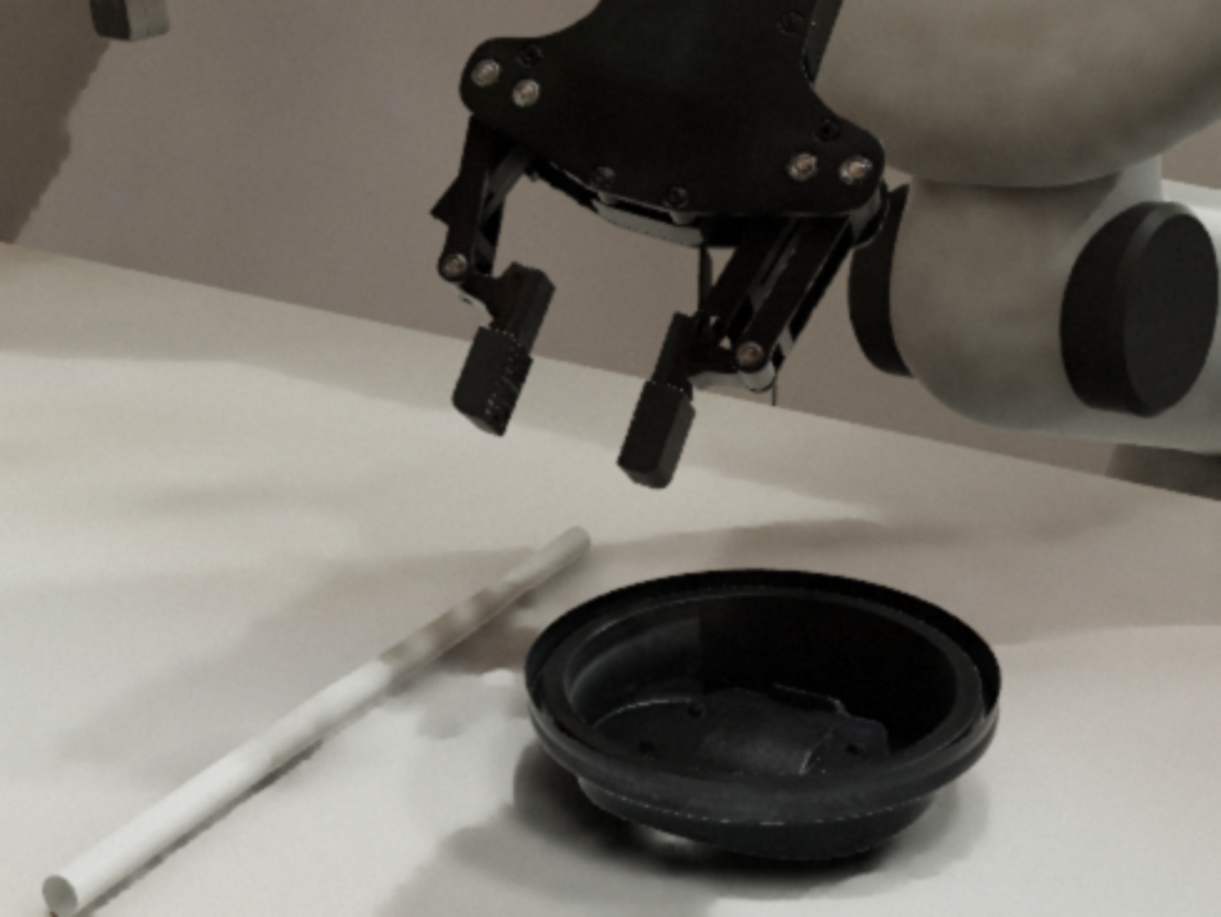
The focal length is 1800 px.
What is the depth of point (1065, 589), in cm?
45.4
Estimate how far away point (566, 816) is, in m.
0.339
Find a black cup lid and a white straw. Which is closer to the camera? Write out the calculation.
Black cup lid: pixel (698, 676), depth ≈ 38.6 cm
White straw: pixel (68, 893), depth ≈ 31.0 cm
Comparison: 31.0 < 38.6
Answer: white straw
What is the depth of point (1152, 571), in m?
0.466
